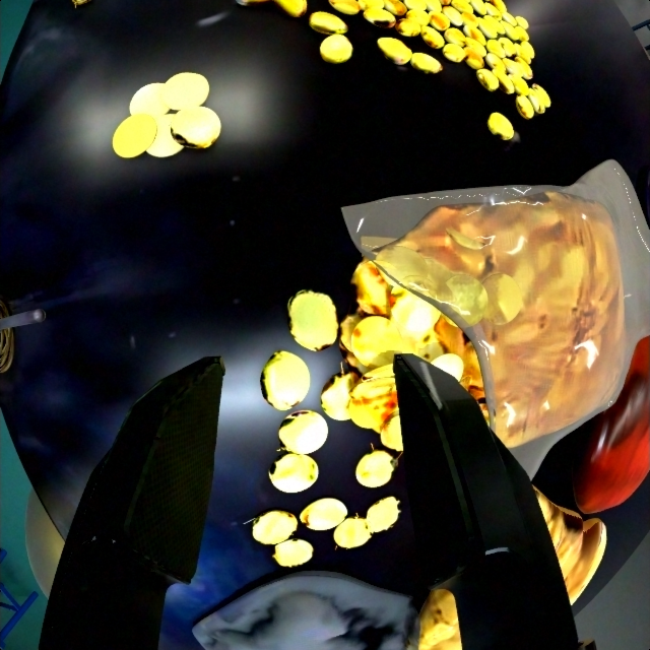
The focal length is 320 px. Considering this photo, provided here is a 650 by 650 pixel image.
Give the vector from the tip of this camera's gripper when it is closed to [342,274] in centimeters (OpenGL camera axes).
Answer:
(1.5, 4.2, -11.7)

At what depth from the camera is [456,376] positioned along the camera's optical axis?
19.1 centimetres

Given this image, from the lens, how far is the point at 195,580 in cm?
18.9

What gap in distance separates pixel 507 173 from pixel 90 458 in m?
0.40

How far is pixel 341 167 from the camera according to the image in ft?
0.63

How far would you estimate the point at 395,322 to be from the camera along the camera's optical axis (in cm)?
19.3

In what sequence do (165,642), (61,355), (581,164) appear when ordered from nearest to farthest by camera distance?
(61,355) → (165,642) → (581,164)

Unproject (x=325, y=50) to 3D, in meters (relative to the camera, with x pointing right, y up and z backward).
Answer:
(0.000, 0.200, -0.170)

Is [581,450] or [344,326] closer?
[344,326]

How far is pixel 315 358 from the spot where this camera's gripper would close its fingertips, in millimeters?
118

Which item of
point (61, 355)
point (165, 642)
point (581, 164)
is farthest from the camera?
point (581, 164)

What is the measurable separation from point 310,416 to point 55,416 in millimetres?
181

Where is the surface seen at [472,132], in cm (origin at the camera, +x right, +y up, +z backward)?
(12.6, 16.4, -21.5)

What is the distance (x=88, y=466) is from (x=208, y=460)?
0.19 metres

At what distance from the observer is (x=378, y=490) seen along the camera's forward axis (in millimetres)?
220

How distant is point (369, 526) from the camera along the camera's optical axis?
216mm

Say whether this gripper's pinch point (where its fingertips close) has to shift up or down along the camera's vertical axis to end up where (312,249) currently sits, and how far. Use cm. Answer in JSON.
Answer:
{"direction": "up", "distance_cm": 5.7}

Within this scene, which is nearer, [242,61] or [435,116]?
[242,61]

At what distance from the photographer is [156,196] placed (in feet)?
0.54

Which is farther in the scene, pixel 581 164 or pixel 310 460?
pixel 581 164

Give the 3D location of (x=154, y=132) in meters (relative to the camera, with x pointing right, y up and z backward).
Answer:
(-0.106, 0.120, -0.152)

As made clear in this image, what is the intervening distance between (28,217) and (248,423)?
21.0 cm

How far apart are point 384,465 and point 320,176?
20.6 centimetres

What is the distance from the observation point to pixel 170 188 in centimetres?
16.5

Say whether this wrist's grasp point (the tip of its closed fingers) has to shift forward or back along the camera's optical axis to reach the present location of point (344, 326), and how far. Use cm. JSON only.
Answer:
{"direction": "forward", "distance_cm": 11.0}

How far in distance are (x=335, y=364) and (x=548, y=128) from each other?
0.35 m

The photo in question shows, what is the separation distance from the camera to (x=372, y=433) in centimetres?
21.3
